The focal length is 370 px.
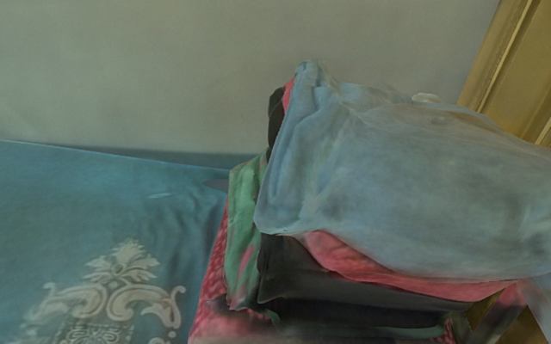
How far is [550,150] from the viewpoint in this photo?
38.2 cm

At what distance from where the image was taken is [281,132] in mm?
301

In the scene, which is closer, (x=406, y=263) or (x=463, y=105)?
(x=406, y=263)

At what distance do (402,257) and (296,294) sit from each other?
0.156m

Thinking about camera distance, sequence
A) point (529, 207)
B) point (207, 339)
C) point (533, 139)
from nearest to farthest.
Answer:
1. point (529, 207)
2. point (207, 339)
3. point (533, 139)

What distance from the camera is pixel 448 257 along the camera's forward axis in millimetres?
280

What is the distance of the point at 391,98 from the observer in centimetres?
48.9

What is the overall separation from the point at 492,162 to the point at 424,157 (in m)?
0.052

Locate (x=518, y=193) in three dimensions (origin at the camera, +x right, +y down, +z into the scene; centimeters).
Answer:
(17.8, 1.5, 27.0)

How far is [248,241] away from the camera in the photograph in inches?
16.76

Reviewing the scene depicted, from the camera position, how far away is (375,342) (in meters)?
0.430

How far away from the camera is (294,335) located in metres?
0.428

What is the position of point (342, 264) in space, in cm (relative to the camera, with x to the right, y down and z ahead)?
(5.6, 7.8, 30.9)

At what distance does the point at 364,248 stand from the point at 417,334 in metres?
0.218

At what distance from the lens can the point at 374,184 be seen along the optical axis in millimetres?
280

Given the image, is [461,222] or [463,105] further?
[463,105]

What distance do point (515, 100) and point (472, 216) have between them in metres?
0.312
